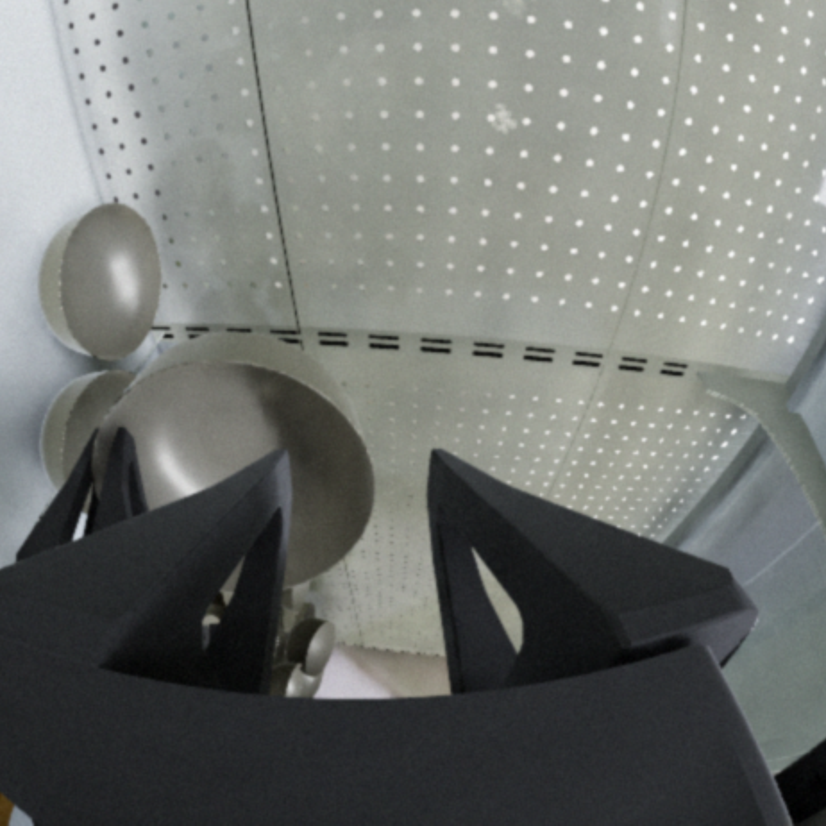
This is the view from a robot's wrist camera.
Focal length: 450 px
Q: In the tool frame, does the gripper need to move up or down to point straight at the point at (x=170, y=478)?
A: down
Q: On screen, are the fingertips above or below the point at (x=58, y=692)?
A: above
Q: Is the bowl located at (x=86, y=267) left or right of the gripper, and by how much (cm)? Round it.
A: left: 23 centimetres
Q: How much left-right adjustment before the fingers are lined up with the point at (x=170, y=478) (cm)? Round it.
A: left: 10 centimetres
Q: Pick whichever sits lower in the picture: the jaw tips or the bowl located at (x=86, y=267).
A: the jaw tips
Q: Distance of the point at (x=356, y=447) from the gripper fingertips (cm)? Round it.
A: 11 centimetres
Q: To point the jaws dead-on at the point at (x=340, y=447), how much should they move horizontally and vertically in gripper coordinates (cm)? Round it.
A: left: 1 centimetre; down: 6 centimetres
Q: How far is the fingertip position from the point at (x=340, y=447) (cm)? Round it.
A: 12 centimetres
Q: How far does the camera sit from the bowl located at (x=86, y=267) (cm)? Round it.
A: 33 centimetres
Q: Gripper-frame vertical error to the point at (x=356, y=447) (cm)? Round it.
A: down: 5 centimetres
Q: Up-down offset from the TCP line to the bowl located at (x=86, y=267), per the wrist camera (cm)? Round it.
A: up: 2 centimetres
